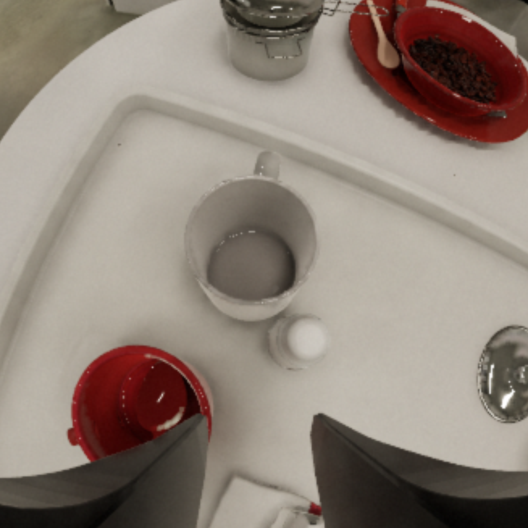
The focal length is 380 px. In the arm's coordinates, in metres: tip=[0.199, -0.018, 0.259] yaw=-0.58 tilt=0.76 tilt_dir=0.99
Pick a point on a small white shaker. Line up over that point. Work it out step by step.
Small white shaker: pixel (304, 349)
Spot straight below the gripper: (254, 382)
Error right in the picture ≈ 0.030 m
Error up in the picture ≈ 0.025 m
Picture right, in the arm's axes = (cos(yaw), sin(yaw)) = (cos(-0.58), sin(-0.58)) = (0.836, -0.548)
Picture up, in the arm's axes = (-sin(yaw), cos(yaw)) = (0.548, 0.836)
Move = error right · picture right + error up · picture up = 0.030 · (0.836, -0.548) + 0.025 · (0.548, 0.836) = (0.039, 0.004) m
New position = tip + move = (0.199, -0.018) + (0.039, 0.004) = (0.238, -0.014) m
Distance to move = √(0.039² + 0.004²) = 0.039 m
Lined up before the move (within 0.02 m)? 0.039 ≥ 0.02, so no
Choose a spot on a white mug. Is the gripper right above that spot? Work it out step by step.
White mug: pixel (259, 246)
Spot straight below the gripper: (254, 382)
Error right in the picture ≈ 0.004 m
Error up in the picture ≈ 0.111 m
Picture right, in the arm's axes = (cos(yaw), sin(yaw)) = (cos(-0.58), sin(-0.58)) = (0.836, -0.548)
Picture up, in the arm's axes = (-sin(yaw), cos(yaw)) = (0.548, 0.836)
Move = error right · picture right + error up · picture up = 0.004 · (0.836, -0.548) + 0.111 · (0.548, 0.836) = (0.064, 0.091) m
New position = tip + move = (0.199, -0.018) + (0.064, 0.091) = (0.263, 0.073) m
Distance to move = √(0.064² + 0.091²) = 0.111 m
Lined up (within 0.02 m)? 0.111 ≥ 0.02, so no
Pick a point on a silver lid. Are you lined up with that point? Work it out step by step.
Silver lid: pixel (523, 386)
Spot straight below the gripper: (254, 382)
Error right in the picture ≈ 0.253 m
Error up in the picture ≈ -0.021 m
Picture right, in the arm's axes = (cos(yaw), sin(yaw)) = (cos(-0.58), sin(-0.58)) = (0.836, -0.548)
Picture up, in the arm's axes = (-sin(yaw), cos(yaw)) = (0.548, 0.836)
Move = error right · picture right + error up · picture up = 0.253 · (0.836, -0.548) + (-0.021) · (0.548, 0.836) = (0.200, -0.156) m
New position = tip + move = (0.199, -0.018) + (0.200, -0.156) = (0.399, -0.174) m
Distance to move = √(0.200² + (-0.156)²) = 0.254 m
Lined up (within 0.02 m)? 0.254 ≥ 0.02, so no
